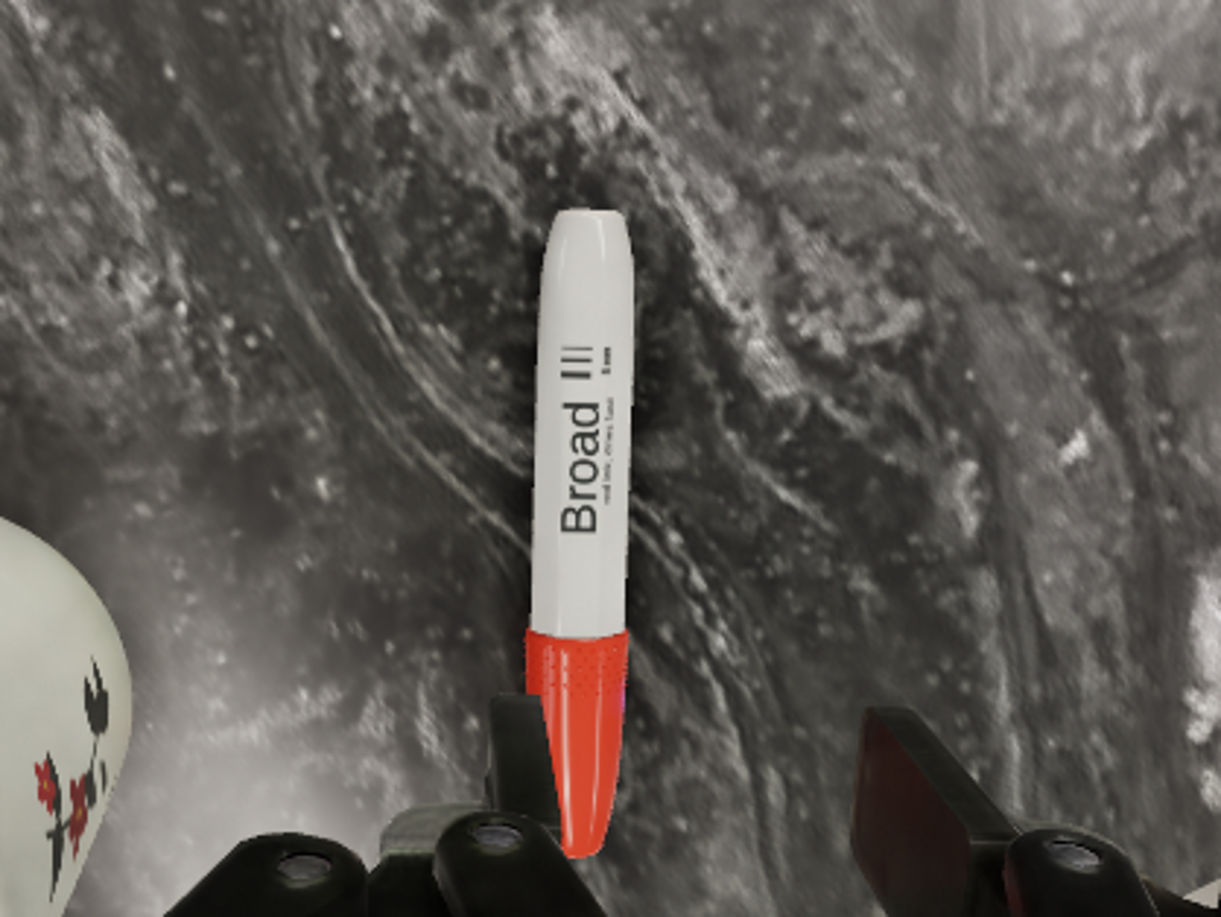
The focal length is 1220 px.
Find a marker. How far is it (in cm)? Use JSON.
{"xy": [568, 322], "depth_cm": 24.6}
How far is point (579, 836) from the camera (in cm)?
26.3
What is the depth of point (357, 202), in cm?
25.3
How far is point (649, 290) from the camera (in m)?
0.26
